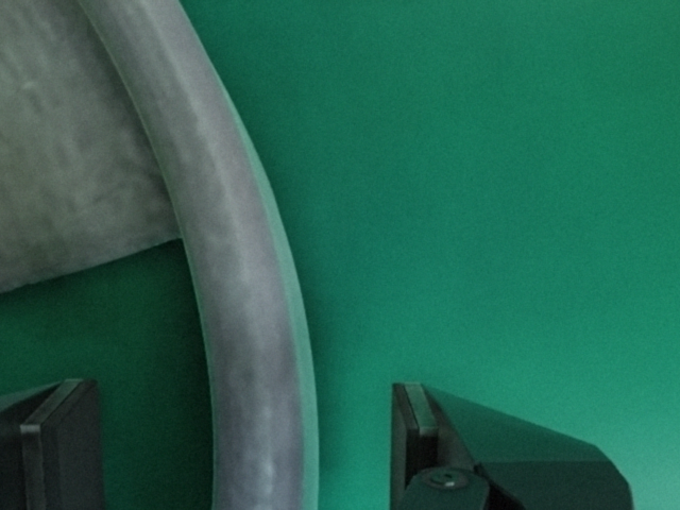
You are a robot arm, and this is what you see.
What's the distance to the point at (90, 145) from the camera position? [cm] Format: JSON

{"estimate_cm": 15.2}

Quick one: depth of the point at (50, 353)? [cm] Format: JSON

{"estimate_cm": 15.6}

Give the depth of the point at (201, 370) relative to the camera. [cm] Format: JSON

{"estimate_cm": 15.6}

The point at (401, 124) is how far from the camera? [cm] Format: JSON

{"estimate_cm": 16.0}

How far does the camera sit from the point at (595, 187)? [cm] Format: JSON

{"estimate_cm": 16.0}

